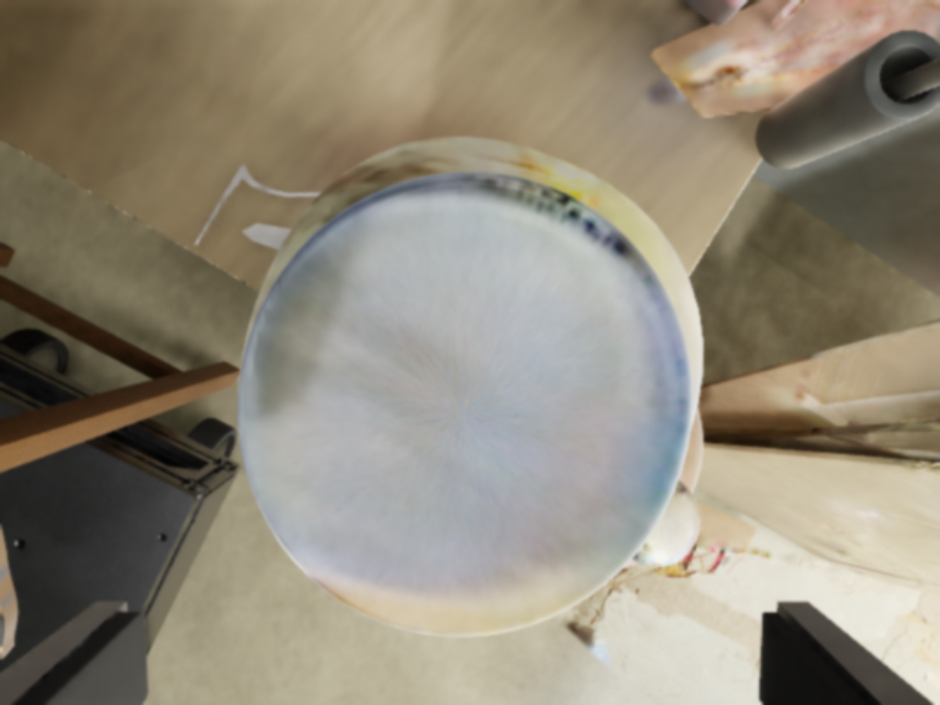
pre-approach end effector alignment for the thin angular offcut at pixel (235, 179):
left by 3.7 in, up by 3.7 in
in-plane offset from the gripper's centerline to the point at (564, 275):
right by 0.7 in, up by 2.0 in
fingertip-nearest of the small white offcut at pixel (266, 235), the point at (315, 494):
the point at (315, 494)
the point at (542, 391) side relative to gripper (left/right):
right
the point at (542, 391) vertical offset from gripper line, tool frame:
up by 1.2 in
gripper advance needed to reach the thin angular offcut at pixel (235, 179):
7.0 in
